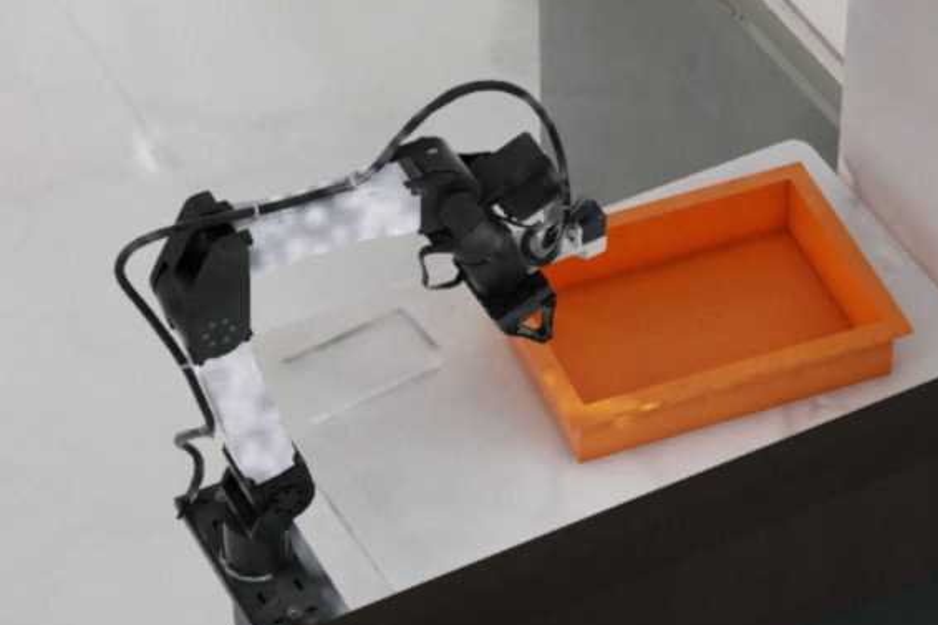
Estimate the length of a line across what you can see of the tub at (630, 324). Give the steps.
Actual size ~ 38.6 cm
Edges: (520, 359), (866, 260)
Size in the image = sqrt((866 - 520)**2 + (359 - 260)**2) = 360 px
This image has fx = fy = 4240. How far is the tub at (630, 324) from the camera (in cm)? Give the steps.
Depth = focal length * actual size / size in the image = 4240 * 38.6 / 360 = 454.6 cm
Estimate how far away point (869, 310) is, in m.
4.379
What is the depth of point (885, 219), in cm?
456.7
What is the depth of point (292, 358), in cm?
441.0
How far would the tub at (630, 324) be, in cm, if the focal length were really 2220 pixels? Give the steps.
Depth = focal length * actual size / size in the image = 2220 * 38.6 / 360 = 238.0 cm
